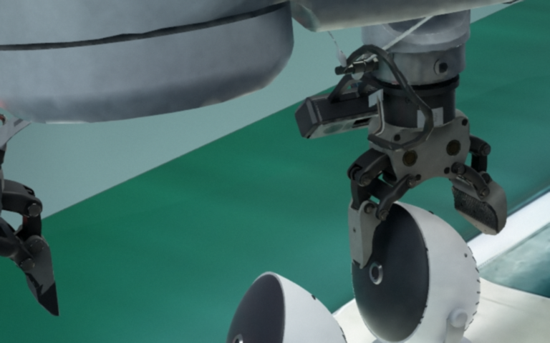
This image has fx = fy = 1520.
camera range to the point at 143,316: 137 cm
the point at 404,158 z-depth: 115 cm
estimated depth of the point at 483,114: 179 cm
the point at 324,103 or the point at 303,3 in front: The point at 303,3
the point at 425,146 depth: 116 cm
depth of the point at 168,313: 137 cm
